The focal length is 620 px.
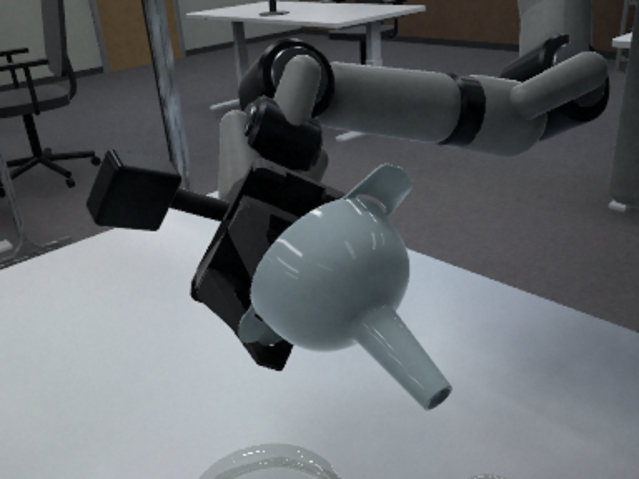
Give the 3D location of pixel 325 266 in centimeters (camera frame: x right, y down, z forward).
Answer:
(0.2, 1.2, 26.1)

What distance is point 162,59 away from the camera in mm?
1154

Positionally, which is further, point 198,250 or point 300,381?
point 198,250

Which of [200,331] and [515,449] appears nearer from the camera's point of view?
[515,449]

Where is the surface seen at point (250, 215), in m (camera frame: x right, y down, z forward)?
(-0.038, -0.013, 0.336)

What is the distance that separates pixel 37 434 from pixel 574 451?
0.525m

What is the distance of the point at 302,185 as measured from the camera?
0.368 meters

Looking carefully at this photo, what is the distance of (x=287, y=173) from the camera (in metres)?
0.363

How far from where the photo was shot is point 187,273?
3.022 feet

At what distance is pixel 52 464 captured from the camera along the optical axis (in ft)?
1.935

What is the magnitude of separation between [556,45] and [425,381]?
1.464ft

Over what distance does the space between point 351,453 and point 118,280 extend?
1.600 ft

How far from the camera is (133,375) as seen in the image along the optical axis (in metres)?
0.708

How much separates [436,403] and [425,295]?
57.5cm

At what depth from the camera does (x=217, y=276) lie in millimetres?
357

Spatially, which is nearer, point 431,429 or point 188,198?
point 188,198

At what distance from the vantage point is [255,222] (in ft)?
1.101
